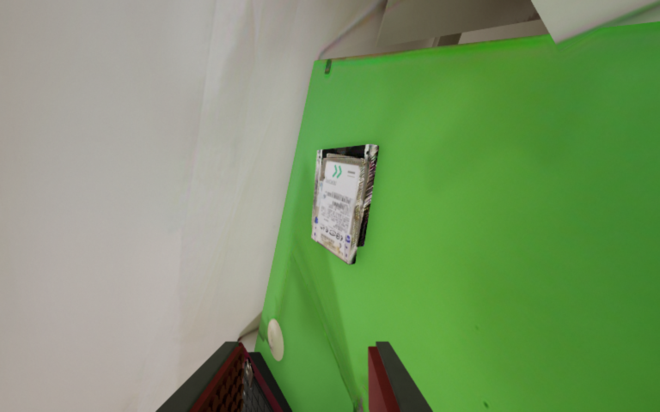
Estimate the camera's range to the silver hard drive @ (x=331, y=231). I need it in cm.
24.3 centimetres
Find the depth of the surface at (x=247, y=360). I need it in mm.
343 millimetres
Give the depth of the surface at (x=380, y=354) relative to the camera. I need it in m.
0.077 metres
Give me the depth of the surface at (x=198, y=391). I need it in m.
0.060 metres
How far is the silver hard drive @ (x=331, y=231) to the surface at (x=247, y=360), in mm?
251 millimetres
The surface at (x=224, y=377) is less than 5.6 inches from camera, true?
yes
